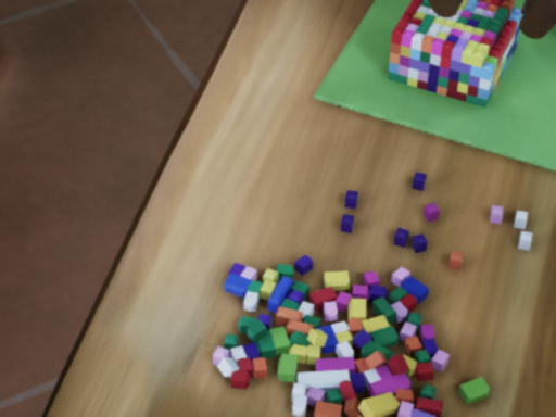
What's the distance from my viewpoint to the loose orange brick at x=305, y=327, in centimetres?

The loose orange brick at x=305, y=327 sits about 90.5 cm away.

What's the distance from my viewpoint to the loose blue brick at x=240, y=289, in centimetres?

The loose blue brick at x=240, y=289 sits about 93.2 cm away.

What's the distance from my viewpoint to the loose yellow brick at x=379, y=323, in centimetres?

The loose yellow brick at x=379, y=323 sits about 91.2 cm away.

